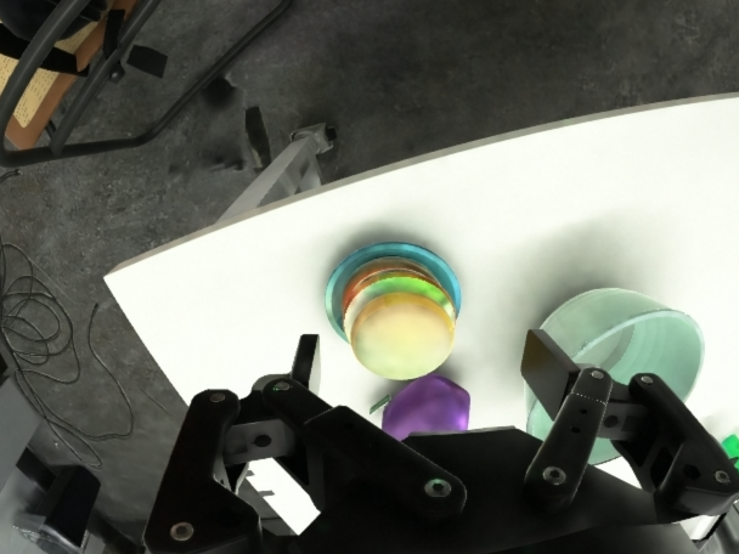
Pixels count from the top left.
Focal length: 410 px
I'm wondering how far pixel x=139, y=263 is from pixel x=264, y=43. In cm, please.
About 82.1 cm.
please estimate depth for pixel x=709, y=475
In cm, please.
About 6.7 cm.
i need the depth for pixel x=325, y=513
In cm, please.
About 7.3 cm.
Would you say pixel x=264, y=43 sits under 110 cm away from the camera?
Yes.
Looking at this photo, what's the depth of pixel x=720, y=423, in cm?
About 42.6 cm.
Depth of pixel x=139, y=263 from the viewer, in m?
About 0.279 m.
